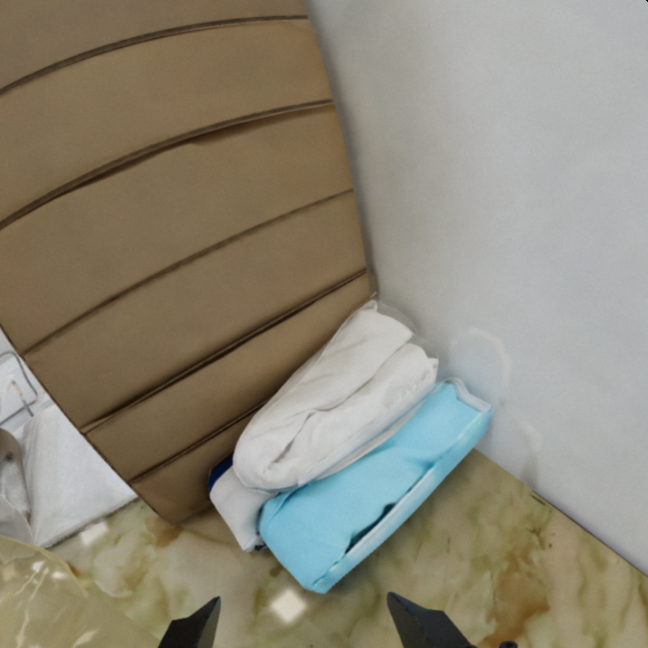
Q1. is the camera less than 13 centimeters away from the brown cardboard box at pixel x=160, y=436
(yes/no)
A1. No.

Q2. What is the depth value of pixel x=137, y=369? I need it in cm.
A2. 24.1 centimeters.

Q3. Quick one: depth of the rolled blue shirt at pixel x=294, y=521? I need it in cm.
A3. 26.2 centimeters.

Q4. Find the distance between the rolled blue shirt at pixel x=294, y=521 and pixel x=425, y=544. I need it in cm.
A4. 12.7 centimeters.

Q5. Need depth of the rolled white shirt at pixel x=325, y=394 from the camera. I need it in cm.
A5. 31.0 centimeters.

